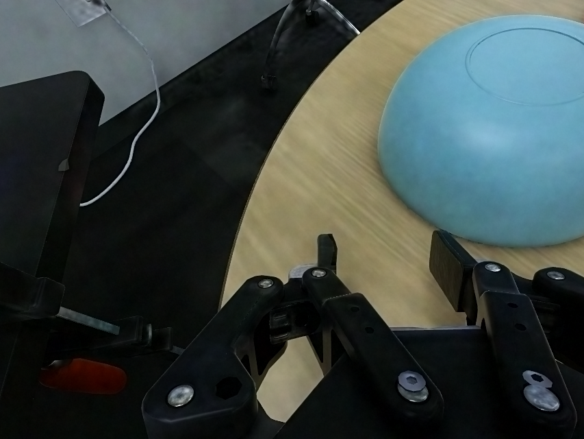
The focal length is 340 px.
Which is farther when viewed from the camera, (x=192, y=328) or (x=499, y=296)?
(x=192, y=328)

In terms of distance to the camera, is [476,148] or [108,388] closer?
[476,148]

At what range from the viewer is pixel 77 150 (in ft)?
0.781

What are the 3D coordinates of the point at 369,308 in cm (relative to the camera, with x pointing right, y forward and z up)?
(2.1, 9.3, -2.4)

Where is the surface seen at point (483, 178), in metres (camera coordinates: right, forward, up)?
(0.103, 0.178, 0.022)

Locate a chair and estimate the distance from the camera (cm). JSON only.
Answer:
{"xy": [265, 81], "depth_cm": 139.5}

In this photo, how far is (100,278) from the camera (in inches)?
44.50

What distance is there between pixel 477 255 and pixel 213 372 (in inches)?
7.22

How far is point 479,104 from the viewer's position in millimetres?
180

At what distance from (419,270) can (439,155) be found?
7.1 cm

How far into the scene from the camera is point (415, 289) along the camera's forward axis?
0.203 metres

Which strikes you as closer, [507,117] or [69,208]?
[507,117]

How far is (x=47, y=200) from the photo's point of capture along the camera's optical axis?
21.2 centimetres

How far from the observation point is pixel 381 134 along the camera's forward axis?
0.793ft

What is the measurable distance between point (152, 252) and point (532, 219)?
112.8 centimetres

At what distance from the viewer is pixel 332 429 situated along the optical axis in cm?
6.7

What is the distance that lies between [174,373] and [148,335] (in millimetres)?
157

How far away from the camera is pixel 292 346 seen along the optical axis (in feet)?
0.659
